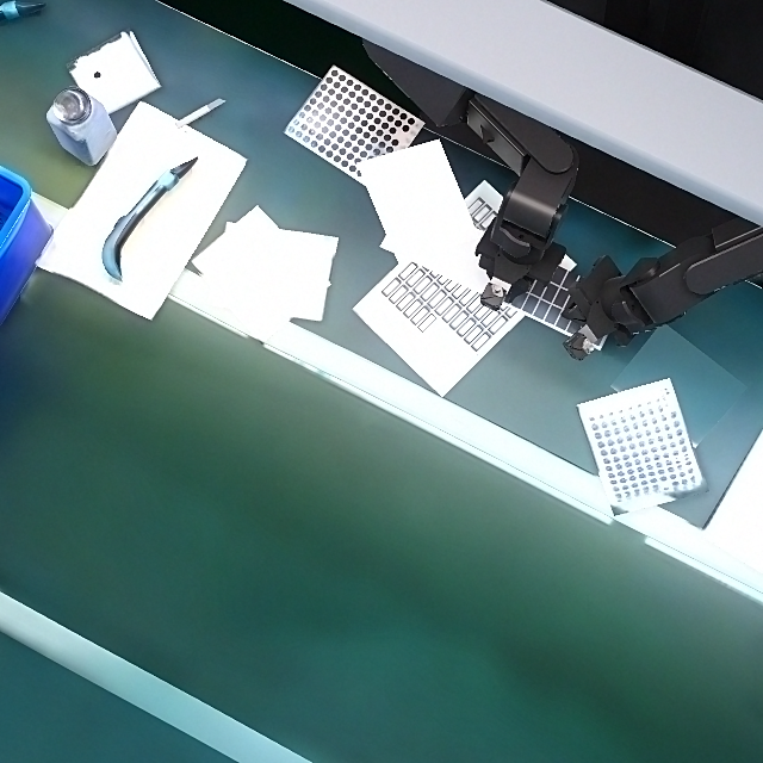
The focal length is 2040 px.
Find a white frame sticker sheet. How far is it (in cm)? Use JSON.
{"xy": [398, 315], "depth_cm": 265.5}
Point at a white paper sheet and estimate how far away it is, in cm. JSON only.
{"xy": [433, 202], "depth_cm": 268.8}
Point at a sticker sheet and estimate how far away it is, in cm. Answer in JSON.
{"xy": [656, 444], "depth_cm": 259.4}
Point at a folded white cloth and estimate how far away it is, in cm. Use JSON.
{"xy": [135, 78], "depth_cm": 275.0}
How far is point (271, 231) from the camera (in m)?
2.690
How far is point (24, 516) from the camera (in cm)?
261.6
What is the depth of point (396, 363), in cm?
264.2
